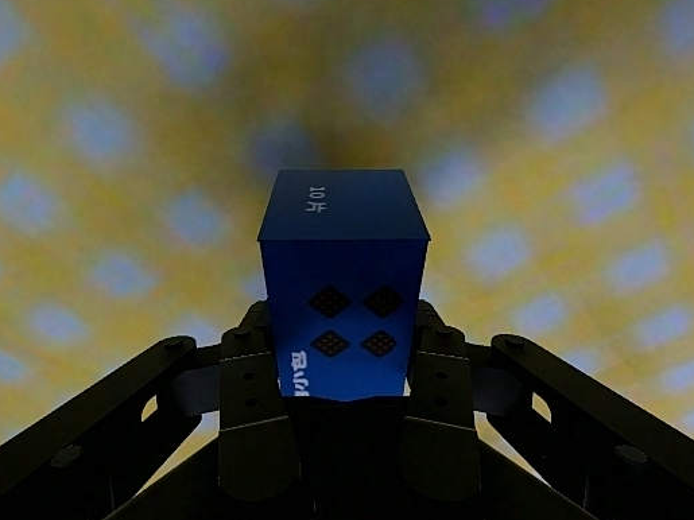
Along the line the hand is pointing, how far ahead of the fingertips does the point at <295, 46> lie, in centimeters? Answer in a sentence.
The remaining forward travel before the fingers are even with the point at <295, 46> is 1.6cm.

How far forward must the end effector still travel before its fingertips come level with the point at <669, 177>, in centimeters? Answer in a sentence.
Moving straight along its axis, the tool tip reaches the level of the point at <669, 177> after 3.8cm.

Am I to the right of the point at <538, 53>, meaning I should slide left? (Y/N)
N.

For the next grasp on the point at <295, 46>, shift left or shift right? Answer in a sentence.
Compared with the jaws, the point at <295, 46> is off to the left.

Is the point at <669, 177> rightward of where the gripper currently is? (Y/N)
Y.

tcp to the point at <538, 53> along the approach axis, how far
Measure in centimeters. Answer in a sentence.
The approach depth from the fingertips to the point at <538, 53> is about 1.9cm.

